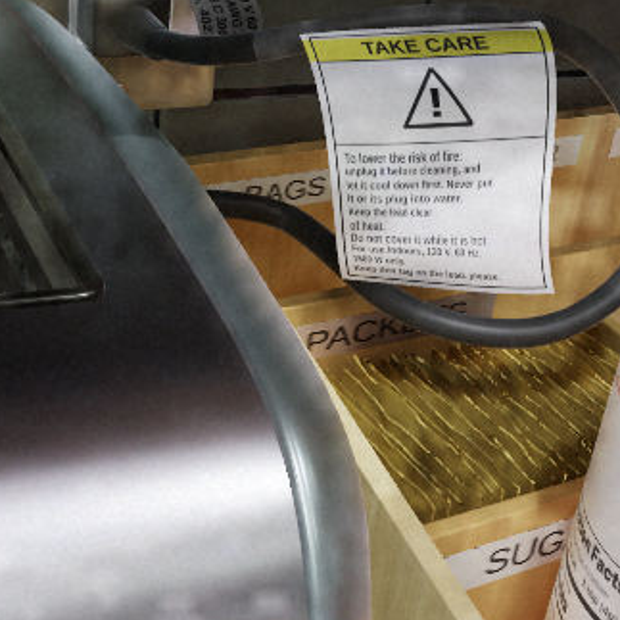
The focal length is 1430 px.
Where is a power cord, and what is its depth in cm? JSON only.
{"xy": [463, 116], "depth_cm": 35.8}
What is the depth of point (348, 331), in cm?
40.5
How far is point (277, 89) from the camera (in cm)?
49.5
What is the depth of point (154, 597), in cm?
21.6
